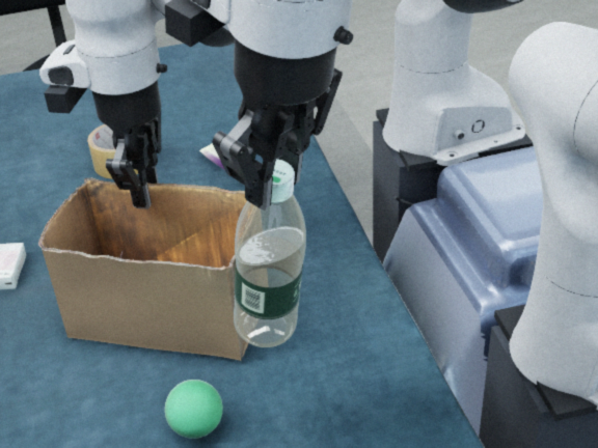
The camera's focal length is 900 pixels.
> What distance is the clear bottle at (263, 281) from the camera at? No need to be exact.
81 centimetres
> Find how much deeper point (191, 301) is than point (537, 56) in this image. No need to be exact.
15 centimetres
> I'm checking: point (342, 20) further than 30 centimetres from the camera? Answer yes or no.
yes
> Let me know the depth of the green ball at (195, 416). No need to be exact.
96 centimetres
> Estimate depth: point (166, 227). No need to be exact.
114 centimetres
